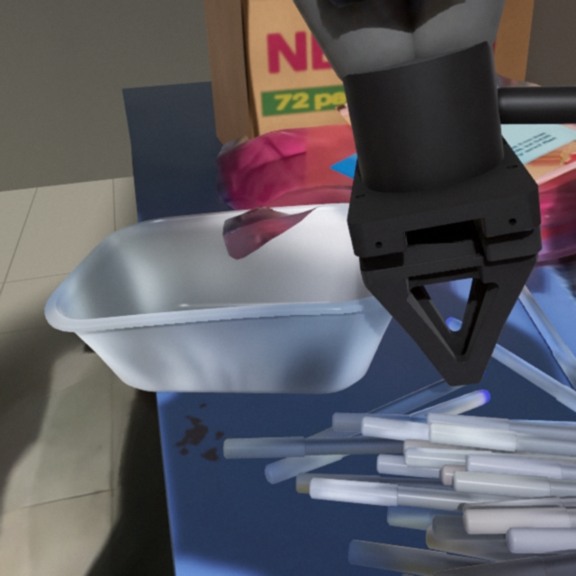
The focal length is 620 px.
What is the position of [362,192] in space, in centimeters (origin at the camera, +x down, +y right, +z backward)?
(-3.8, 3.0, -24.7)

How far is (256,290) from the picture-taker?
1.591 feet

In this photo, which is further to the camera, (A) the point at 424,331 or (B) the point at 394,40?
(A) the point at 424,331

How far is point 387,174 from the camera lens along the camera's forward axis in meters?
0.23

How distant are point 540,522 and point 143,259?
33.1 cm

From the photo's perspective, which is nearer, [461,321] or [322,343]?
[322,343]

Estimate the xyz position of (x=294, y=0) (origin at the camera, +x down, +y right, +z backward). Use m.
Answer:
(-0.098, 0.002, -0.211)

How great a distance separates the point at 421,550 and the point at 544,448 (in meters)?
0.09

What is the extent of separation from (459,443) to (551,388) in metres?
0.10

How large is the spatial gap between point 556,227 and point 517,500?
0.964 feet

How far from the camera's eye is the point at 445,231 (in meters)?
0.25

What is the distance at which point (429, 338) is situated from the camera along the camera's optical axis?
0.884ft

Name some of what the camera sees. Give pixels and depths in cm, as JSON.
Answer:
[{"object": "pen", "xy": [488, 463], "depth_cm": 29.1}, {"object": "white plastic tub", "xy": [306, 313], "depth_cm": 33.6}]

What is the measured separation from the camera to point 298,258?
47.7cm

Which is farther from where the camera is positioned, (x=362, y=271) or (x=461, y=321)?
(x=461, y=321)

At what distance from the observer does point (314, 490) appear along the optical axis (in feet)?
0.98

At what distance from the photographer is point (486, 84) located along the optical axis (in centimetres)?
22.1

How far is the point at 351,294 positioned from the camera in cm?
47.3
